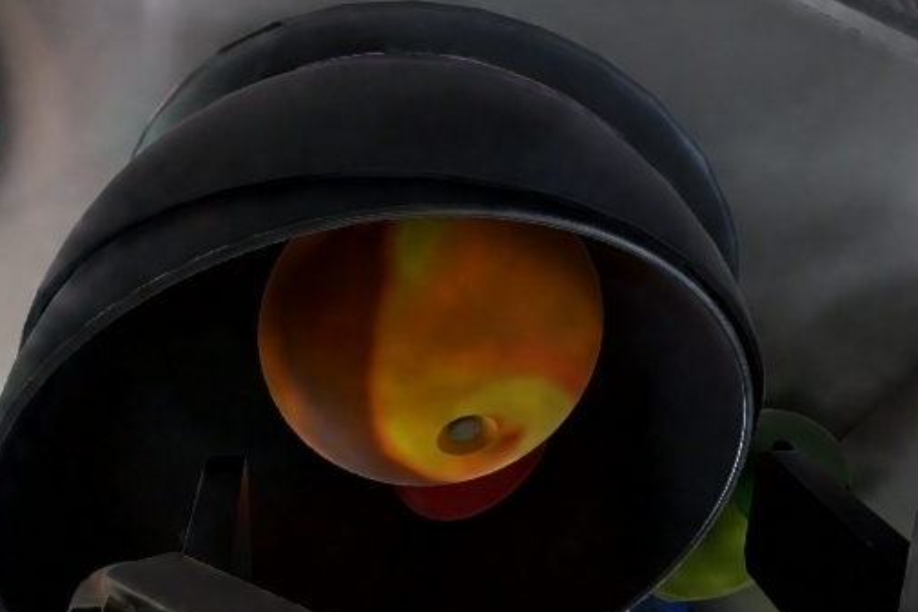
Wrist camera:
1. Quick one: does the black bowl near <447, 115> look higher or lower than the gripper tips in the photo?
higher
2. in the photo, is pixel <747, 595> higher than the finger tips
no
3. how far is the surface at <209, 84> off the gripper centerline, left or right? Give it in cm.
left 5.3 cm
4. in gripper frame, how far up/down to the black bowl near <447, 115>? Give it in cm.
up 5.7 cm
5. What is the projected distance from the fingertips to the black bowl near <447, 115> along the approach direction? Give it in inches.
1.2 in
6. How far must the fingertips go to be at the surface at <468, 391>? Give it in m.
0.033 m
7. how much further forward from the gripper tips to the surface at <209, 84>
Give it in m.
0.095 m
